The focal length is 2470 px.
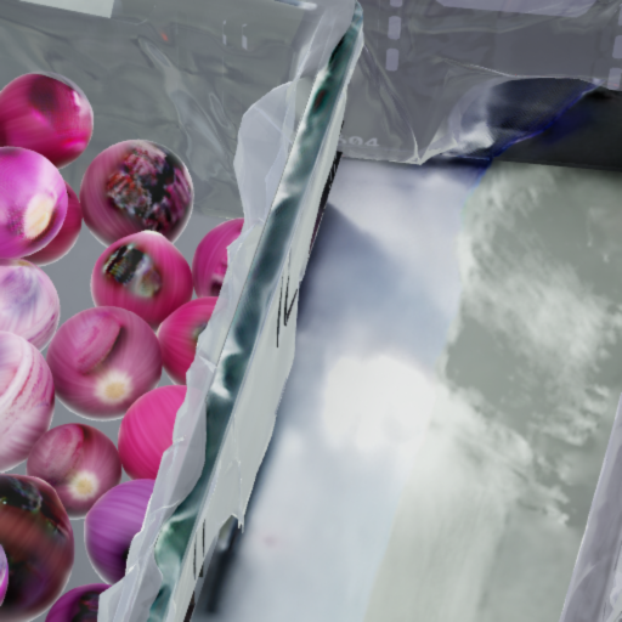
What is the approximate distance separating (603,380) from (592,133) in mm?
202

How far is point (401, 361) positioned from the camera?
172.6cm

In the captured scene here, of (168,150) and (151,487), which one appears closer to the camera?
(151,487)

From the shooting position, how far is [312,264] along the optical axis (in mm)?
1779

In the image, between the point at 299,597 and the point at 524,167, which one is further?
the point at 524,167

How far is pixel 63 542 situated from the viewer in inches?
60.10

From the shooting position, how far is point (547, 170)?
1845mm

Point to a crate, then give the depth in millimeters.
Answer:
(226,383), 1443 millimeters

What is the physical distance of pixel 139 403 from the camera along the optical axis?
159.8cm

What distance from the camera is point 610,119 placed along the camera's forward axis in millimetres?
1800

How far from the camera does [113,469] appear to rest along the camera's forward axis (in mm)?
1590

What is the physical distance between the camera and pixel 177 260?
5.514 feet

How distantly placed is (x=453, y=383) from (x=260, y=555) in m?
0.20

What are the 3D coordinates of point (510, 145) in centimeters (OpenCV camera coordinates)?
(14.8, -12.3, 183.2)

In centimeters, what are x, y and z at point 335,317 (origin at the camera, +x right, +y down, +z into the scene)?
(1.8, 0.5, 174.9)

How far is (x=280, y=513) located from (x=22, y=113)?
1.083 feet

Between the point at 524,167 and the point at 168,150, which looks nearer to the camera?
the point at 168,150

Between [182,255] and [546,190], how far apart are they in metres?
0.30
